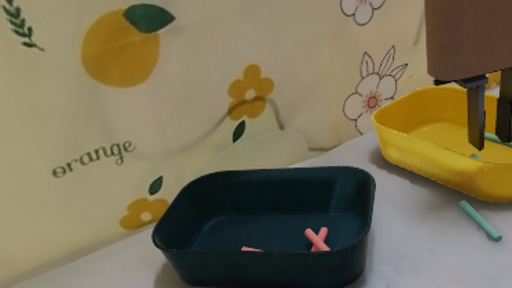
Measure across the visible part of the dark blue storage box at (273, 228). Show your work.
Physical span ≈ 25.3 cm
Edge pixels: (154, 228), (370, 228)
Apparent span = 370 - 154 = 216 px
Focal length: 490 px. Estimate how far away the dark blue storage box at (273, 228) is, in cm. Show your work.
Depth = focal length * physical span / apparent span = 490 * 25.3 / 216 = 57.4 cm
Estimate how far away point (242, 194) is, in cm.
64.1
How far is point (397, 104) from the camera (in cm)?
73.6
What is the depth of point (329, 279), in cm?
49.0
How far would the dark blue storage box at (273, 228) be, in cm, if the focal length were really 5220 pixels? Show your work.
Depth = focal length * physical span / apparent span = 5220 * 25.3 / 216 = 611.4 cm
